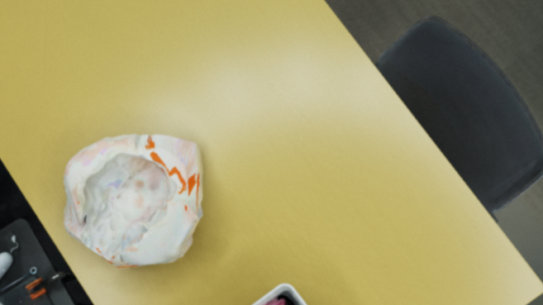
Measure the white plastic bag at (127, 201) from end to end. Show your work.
True size ~ 33.5 cm
Opposite edges: (66, 201), (201, 201)
Size in the image = 201 - 66 = 135 px
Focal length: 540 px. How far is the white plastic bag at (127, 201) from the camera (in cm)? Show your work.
Depth = focal length * true size / size in the image = 540 * 33.5 / 135 = 134.0 cm
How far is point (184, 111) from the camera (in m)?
1.365
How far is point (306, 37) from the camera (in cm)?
137.4
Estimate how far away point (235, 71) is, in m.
1.372
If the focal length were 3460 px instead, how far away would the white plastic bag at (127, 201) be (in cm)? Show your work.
Depth = focal length * true size / size in the image = 3460 * 33.5 / 135 = 858.6 cm
